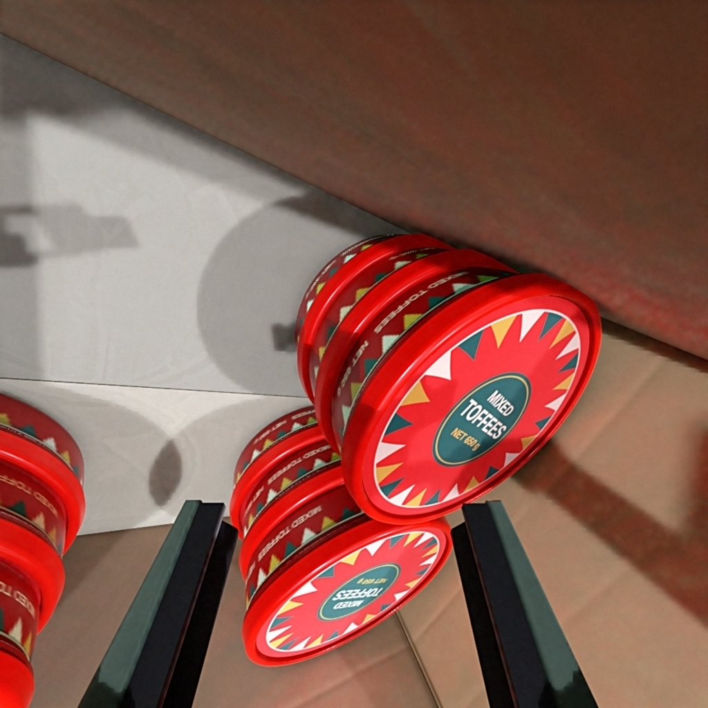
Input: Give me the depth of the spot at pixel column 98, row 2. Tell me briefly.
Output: Roughly 67 millimetres from the viewpoint.
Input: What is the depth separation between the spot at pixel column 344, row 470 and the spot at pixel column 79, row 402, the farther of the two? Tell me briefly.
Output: That's about 83 millimetres.
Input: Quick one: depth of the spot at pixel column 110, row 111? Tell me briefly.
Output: 213 millimetres, roughly.
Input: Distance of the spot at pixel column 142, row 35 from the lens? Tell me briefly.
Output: About 78 millimetres.
